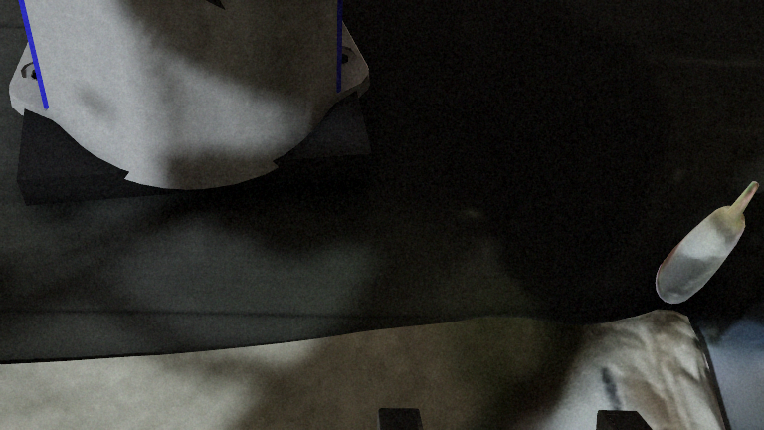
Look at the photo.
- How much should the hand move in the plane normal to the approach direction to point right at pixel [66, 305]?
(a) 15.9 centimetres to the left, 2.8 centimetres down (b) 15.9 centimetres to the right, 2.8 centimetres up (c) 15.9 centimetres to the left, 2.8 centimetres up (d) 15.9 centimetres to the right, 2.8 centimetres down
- a
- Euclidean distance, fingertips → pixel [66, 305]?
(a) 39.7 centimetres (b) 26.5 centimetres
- b
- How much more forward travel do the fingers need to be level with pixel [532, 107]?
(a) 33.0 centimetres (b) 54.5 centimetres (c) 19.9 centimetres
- a
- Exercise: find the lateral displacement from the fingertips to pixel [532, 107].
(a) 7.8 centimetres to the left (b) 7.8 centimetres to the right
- b
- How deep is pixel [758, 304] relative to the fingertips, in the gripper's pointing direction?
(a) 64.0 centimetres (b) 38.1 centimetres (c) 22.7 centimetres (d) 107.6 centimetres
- c
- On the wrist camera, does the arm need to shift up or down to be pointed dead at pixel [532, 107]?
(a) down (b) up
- b
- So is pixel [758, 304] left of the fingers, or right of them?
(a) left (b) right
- b
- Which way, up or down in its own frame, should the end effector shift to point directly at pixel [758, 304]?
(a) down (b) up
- a
